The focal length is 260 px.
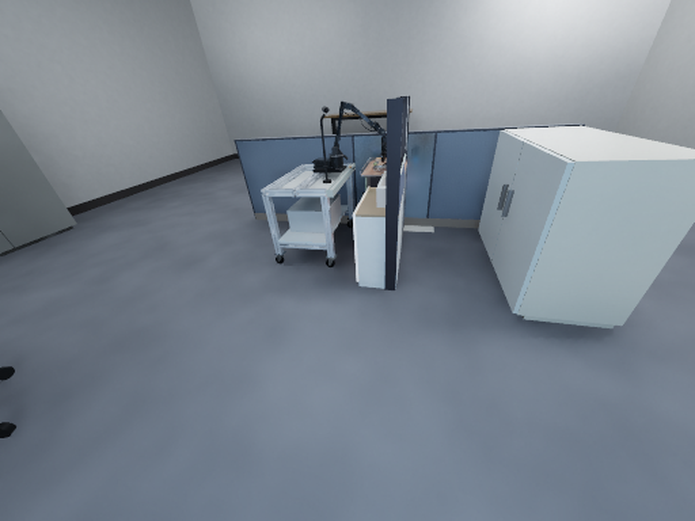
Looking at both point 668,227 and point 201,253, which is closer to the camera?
point 668,227

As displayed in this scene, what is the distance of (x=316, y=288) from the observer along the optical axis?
1.515 metres

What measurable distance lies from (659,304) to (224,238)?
2.721m

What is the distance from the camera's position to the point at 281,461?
792mm

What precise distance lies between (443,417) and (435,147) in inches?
64.53

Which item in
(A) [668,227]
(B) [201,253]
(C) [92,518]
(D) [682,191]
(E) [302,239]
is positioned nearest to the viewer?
(C) [92,518]

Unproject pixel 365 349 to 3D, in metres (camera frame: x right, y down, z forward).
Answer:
(0.080, 0.386, 1.125)

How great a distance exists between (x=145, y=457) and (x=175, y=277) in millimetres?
1142

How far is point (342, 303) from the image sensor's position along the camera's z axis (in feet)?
4.559

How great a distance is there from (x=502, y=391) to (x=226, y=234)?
220.3 cm

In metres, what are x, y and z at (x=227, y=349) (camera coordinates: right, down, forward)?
(-0.545, 0.403, 1.176)

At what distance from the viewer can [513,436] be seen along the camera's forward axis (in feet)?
2.656

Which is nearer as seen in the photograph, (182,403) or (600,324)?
(182,403)

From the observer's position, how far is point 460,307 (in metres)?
1.304

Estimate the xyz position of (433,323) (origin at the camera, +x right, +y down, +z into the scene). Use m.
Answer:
(0.407, 0.298, 1.225)

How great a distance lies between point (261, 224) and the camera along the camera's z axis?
2382 millimetres

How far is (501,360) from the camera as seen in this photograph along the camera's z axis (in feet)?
3.402

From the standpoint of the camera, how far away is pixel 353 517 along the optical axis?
2.220 feet

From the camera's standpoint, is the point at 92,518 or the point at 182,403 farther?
the point at 182,403

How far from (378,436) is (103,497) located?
81.5cm

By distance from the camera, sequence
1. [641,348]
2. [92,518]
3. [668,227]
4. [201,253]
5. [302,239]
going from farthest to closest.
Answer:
1. [201,253]
2. [302,239]
3. [641,348]
4. [668,227]
5. [92,518]

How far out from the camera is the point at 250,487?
0.744 m

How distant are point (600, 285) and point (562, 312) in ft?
0.576
